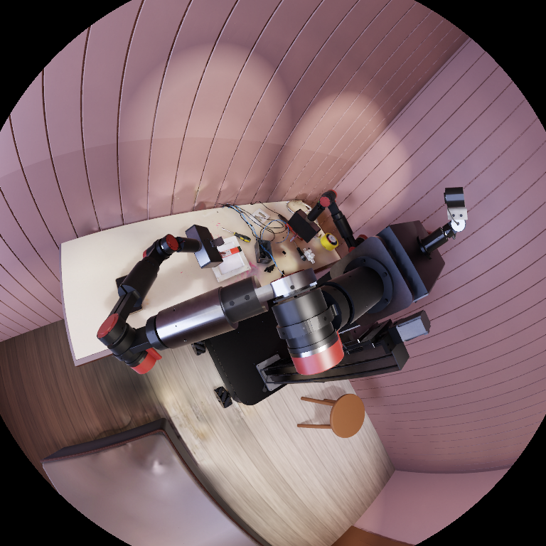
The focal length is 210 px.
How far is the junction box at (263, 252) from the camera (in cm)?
104.1
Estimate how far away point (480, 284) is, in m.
0.782
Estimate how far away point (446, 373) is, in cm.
101.6
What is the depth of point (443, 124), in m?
0.692
